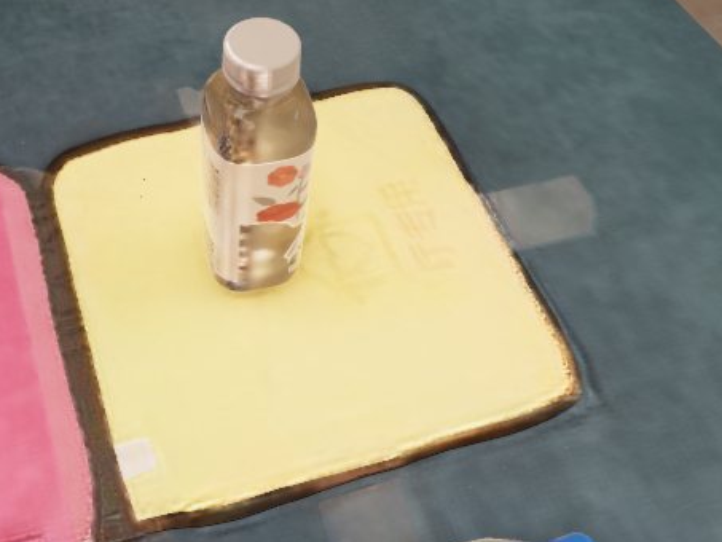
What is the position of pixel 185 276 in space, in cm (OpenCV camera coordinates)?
(-11.3, 0.4, 56.8)

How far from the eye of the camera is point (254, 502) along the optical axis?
1.608ft

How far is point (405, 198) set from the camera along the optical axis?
2.065 feet

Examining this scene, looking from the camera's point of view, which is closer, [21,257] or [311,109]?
[311,109]

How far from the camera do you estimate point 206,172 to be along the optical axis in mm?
496

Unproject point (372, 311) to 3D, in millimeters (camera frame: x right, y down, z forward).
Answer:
(6, 26, 573)

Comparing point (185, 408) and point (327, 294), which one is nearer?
point (185, 408)

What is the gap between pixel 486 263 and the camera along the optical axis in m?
0.606

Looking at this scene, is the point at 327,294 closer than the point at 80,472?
No

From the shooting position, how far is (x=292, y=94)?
460 millimetres

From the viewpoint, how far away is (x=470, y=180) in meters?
0.646

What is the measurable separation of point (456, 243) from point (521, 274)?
47 millimetres

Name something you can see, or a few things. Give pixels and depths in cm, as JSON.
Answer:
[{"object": "yellow cloth", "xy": [440, 367], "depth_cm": 55.6}, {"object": "pale yellow drink bottle", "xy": [239, 206], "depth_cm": 48.9}]

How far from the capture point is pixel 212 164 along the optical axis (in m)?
0.476

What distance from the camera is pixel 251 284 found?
0.554 metres

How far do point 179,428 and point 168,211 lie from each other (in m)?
0.160

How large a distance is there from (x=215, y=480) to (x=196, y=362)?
76mm

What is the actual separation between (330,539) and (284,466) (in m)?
0.047
